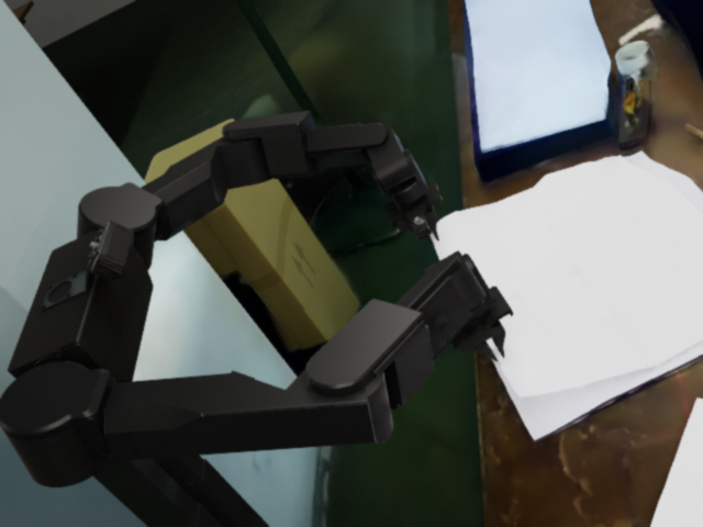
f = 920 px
Find the depth of the white-topped dark blue slab at (x=551, y=60). Measure in cm. Answer in JSON.
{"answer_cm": 208}
Checking: how far is the spot at pixel (x=499, y=102) from my camera right now in cm? Answer in JSON.
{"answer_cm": 206}
Of the two, the spot at pixel (x=405, y=224) and the spot at pixel (x=332, y=390), which is closest to the camera? Answer in JSON.
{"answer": "spot at pixel (x=332, y=390)"}
I need to know which is nearer the camera, the spot at pixel (x=673, y=290) or the spot at pixel (x=252, y=312). Answer in JSON.
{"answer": "spot at pixel (x=673, y=290)"}
